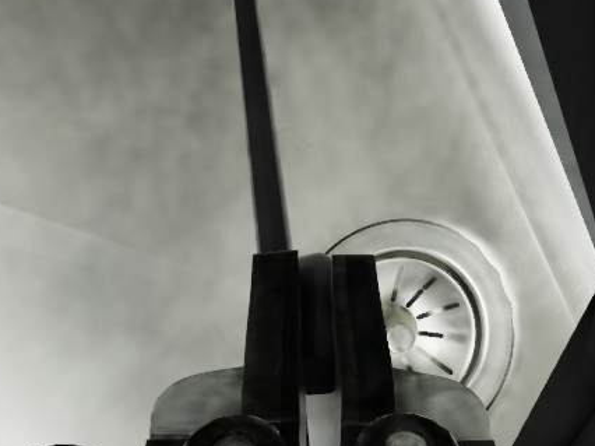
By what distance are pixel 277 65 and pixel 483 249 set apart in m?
0.138

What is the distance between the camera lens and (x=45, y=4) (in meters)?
0.373

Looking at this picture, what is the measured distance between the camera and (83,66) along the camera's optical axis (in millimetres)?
378

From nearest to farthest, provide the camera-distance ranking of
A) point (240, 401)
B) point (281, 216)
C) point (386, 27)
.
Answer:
1. point (240, 401)
2. point (281, 216)
3. point (386, 27)

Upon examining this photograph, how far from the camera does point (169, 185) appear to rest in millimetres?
390

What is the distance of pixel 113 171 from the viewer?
1.261ft

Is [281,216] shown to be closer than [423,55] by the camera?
Yes

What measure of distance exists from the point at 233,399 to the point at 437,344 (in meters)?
0.339

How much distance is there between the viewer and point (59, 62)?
37.6 centimetres

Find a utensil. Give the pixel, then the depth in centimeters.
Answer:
(257, 115), 19.2 centimeters

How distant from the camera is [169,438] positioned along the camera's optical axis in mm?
107

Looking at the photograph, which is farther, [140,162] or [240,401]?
[140,162]

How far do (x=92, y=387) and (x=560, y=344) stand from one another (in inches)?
9.14

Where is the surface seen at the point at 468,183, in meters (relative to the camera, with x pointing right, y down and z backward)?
(0.085, -0.019, -0.422)

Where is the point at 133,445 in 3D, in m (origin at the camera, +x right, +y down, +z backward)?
(-0.075, 0.102, -0.393)

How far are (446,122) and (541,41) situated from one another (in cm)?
40.6

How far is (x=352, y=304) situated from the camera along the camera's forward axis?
4.91 inches

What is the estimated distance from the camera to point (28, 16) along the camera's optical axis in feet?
1.218
